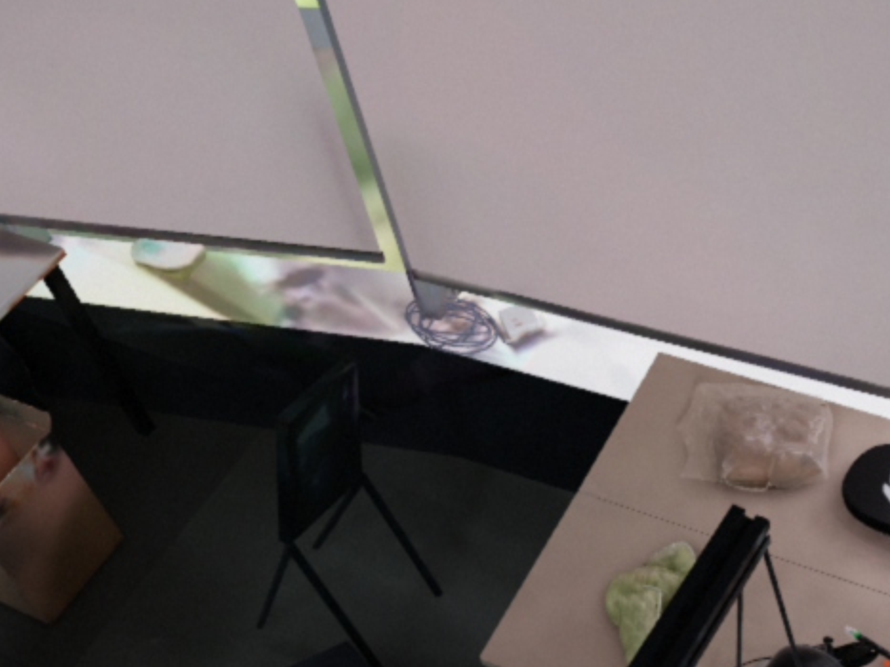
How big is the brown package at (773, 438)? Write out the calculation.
Actual size ≈ 30.6 cm
Endpoints: (678, 431), (828, 443)
Apparent size = √((828 − 678)² + (443 − 431)²) = 150 px
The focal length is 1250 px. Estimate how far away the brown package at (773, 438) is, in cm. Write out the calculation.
Depth = focal length × actual size / apparent size = 1250 × 30.6 / 150 = 255.0 cm
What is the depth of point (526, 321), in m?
3.240
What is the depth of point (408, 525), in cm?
347.2
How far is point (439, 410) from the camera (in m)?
3.473
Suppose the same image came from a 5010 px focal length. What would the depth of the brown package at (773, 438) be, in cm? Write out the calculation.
Depth = focal length × actual size / apparent size = 5010 × 30.6 / 150 = 1022.0 cm
